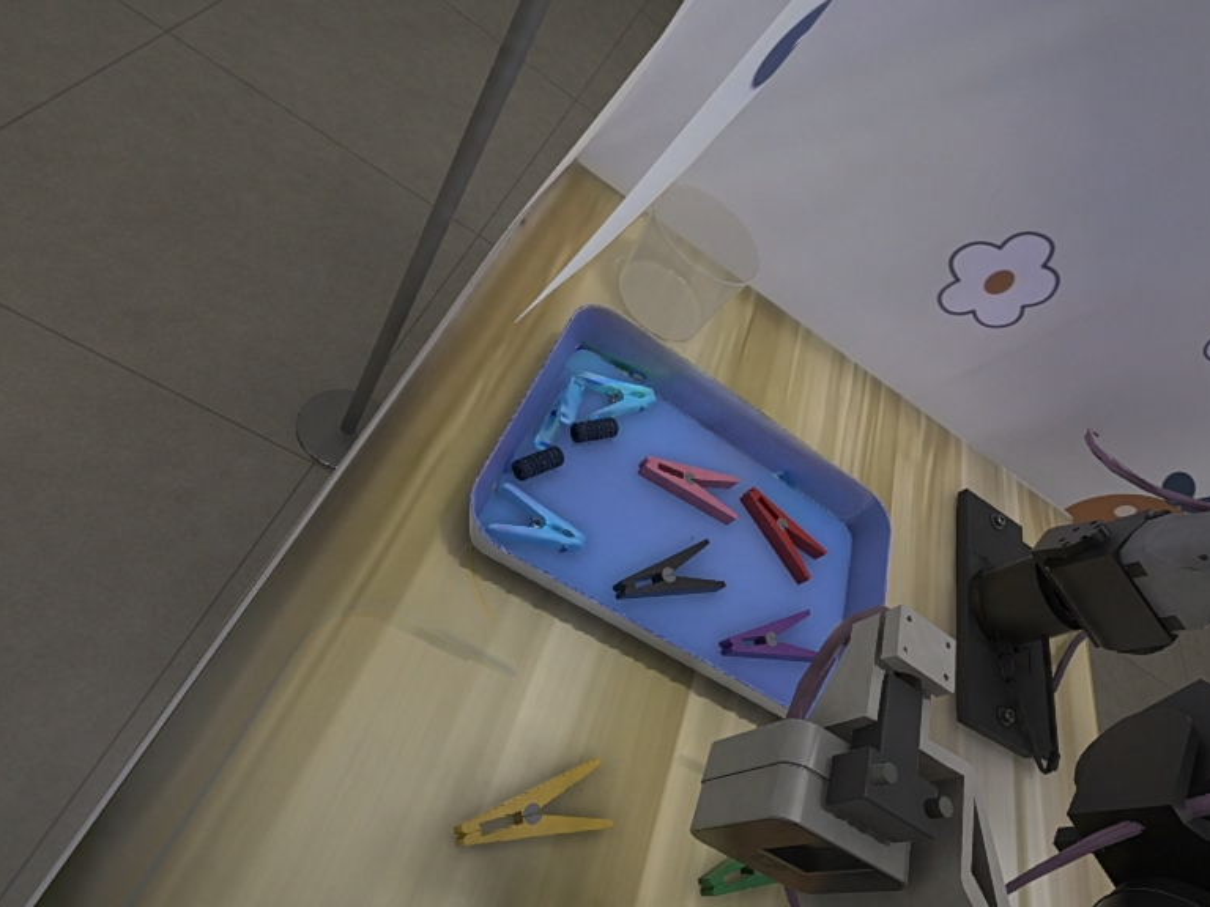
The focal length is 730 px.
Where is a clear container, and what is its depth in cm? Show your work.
Location: (656, 276)
Edge pixels: (631, 313), (733, 212)
Size in pixels = sqrt((733 - 631)^2 + (313 - 212)^2) = 144 px
Actual size ≈ 10.3 cm
Depth = focal length * actual size / size in pixels = 730 * 10.3 / 144 = 52.2 cm
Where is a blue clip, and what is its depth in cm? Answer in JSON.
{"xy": [549, 523], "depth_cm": 40.0}
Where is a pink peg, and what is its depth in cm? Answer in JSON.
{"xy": [667, 473], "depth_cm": 46.1}
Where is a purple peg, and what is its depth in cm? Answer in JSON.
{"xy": [769, 646], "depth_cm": 44.5}
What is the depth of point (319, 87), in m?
1.403
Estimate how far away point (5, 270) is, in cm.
97.7
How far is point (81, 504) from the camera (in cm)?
91.0
